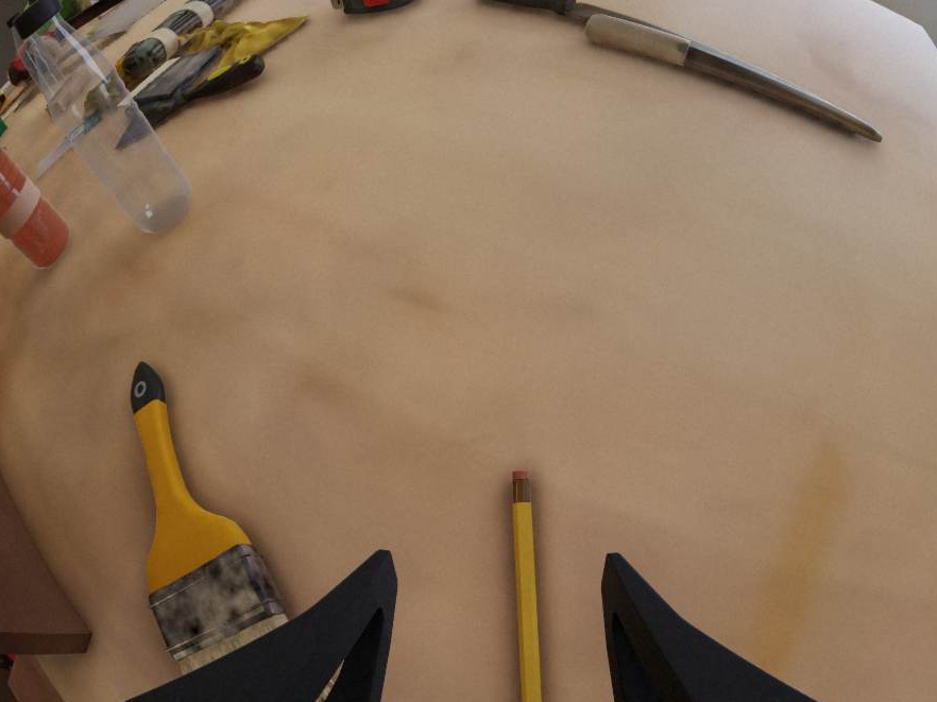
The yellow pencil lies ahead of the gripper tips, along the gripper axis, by 3.0 centimeters.
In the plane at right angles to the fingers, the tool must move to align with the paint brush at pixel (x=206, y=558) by 13.7 centimeters left and 6.5 centimeters down.
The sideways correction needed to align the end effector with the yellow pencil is 0.8 centimeters right.
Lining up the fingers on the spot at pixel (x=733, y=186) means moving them 14.9 centimeters right and 8.9 centimeters up.
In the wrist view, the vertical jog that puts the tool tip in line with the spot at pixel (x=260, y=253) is 4.8 centimeters up.
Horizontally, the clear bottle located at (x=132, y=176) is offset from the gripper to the left.
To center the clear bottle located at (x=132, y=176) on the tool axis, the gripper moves 25.5 centimeters left and 10.8 centimeters up.
